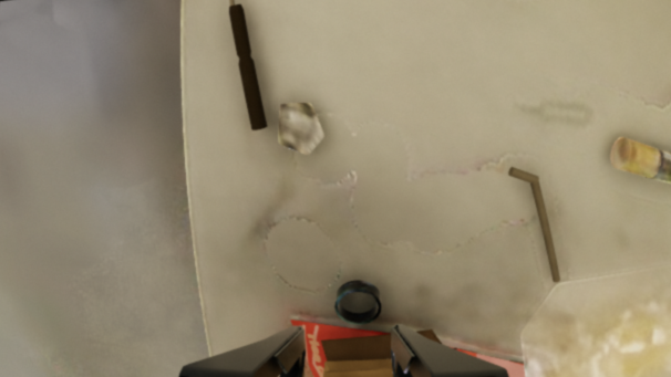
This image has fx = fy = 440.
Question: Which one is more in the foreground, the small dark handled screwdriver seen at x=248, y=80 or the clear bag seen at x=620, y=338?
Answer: The small dark handled screwdriver

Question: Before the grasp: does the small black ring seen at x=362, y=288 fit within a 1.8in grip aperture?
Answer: Yes

